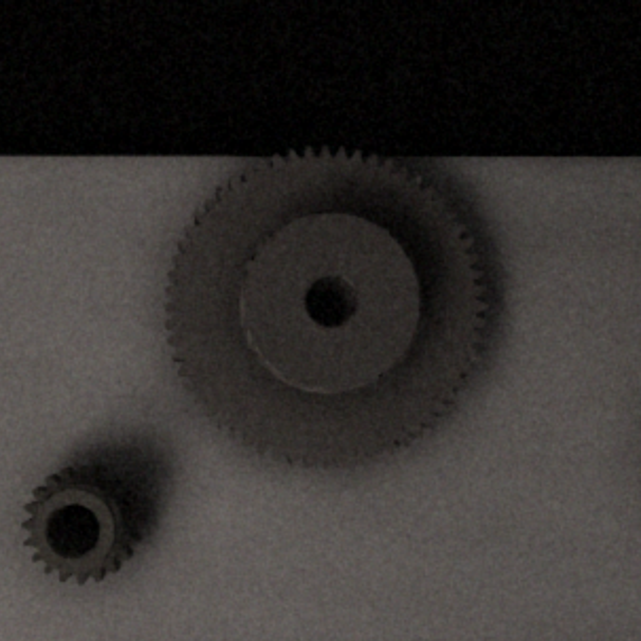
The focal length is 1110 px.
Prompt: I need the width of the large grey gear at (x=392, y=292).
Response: Probably around 2.4 inches.

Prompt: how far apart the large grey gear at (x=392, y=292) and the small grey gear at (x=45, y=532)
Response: It comes to 3.0 inches.

